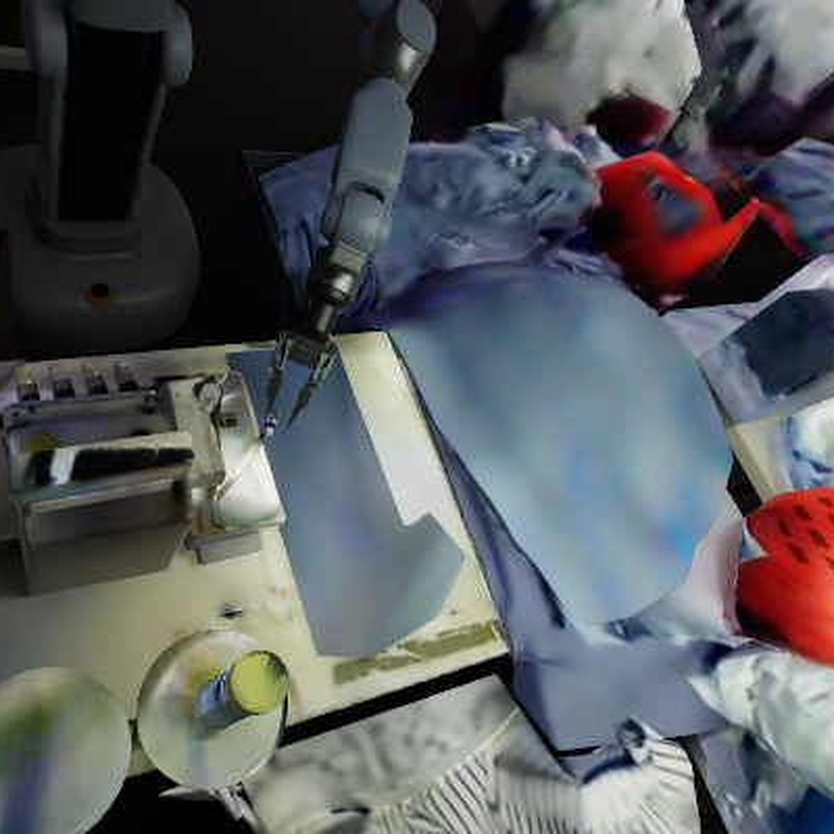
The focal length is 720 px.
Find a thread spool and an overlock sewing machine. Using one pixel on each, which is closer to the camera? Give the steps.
Thread spool: pixel (238, 693), depth ≈ 56.0 cm
Overlock sewing machine: pixel (128, 457), depth ≈ 70.6 cm
Depths: 56.0 < 70.6
Answer: thread spool
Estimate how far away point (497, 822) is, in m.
1.09
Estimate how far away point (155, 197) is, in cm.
191.7
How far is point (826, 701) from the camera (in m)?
1.05
